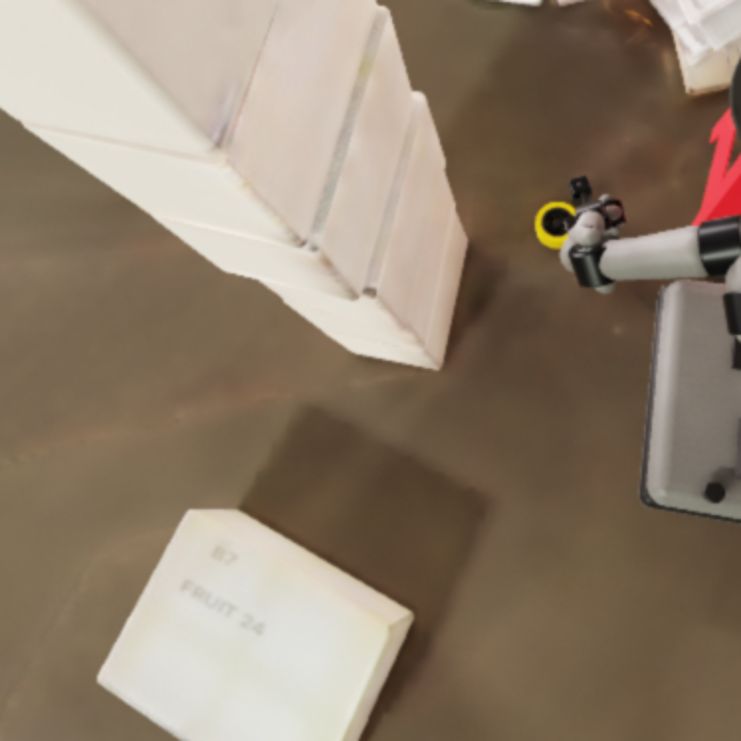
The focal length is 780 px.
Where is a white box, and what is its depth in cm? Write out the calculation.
Pixel: (226, 670)
Opposite edges: (142, 592), (366, 723)
Span in the image = √((366 − 142)² + (723 − 592)²) = 259 px
Physical span ≈ 52.3 cm
Distance = focal length × physical span / span in the image = 780 × 52.3 / 259 = 157.5 cm
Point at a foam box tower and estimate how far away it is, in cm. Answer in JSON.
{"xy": [333, 14], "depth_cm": 86.7}
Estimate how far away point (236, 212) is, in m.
0.831
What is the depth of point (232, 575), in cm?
158.7
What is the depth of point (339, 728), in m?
1.469
